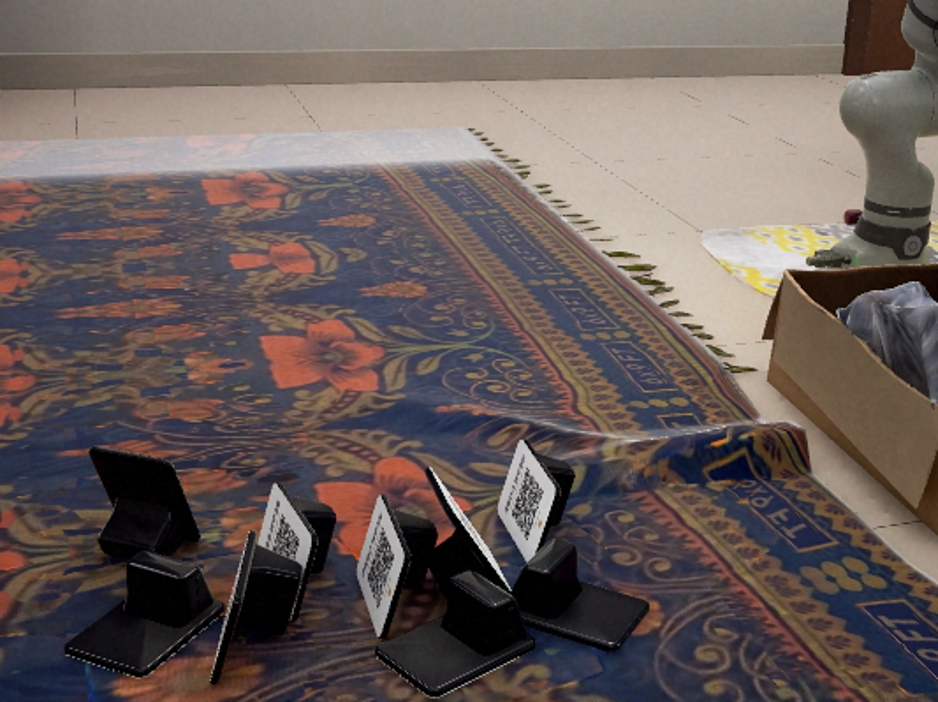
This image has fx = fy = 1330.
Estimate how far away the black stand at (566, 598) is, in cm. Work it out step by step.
Physical span ≈ 12.8 cm
Edges: (524, 565), (624, 643)
Span in the image = √((624 − 524)² + (643 − 565)²) = 127 px
Distance = focal length × physical span ÷ span in the image = 1330 × 12.8 ÷ 127 = 134.0 cm
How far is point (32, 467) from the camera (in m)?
1.64
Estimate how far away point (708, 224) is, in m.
2.79
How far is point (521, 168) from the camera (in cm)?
314.7
